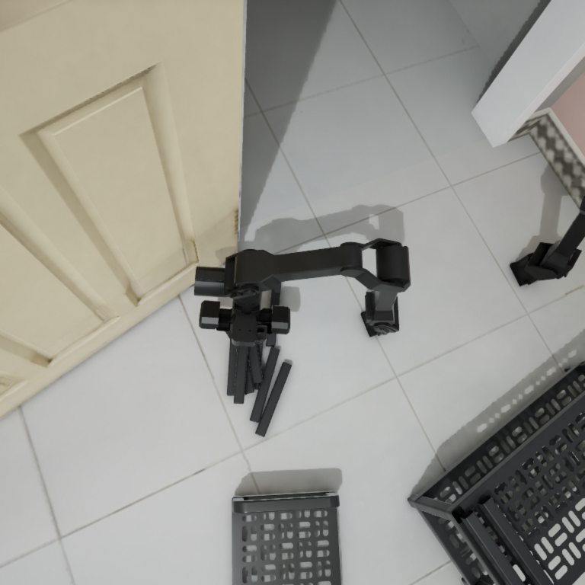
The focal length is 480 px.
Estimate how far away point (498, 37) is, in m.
1.43
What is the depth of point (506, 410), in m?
1.15
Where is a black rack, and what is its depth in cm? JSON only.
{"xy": [513, 468], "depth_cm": 88.5}
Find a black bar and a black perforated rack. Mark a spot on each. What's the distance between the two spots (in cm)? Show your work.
Black bar: at (239, 398), depth ≈ 101.9 cm
Black perforated rack: at (292, 500), depth ≈ 93.5 cm
Gap in the image plane ≈ 21.4 cm
Depth gap = 101.9 - 93.5 = 8.4 cm
Distance = sqrt(gap in the image plane^2 + depth gap^2) = sqrt(21.4^2 + 8.4^2) = 23.0 cm
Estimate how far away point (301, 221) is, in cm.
124.1
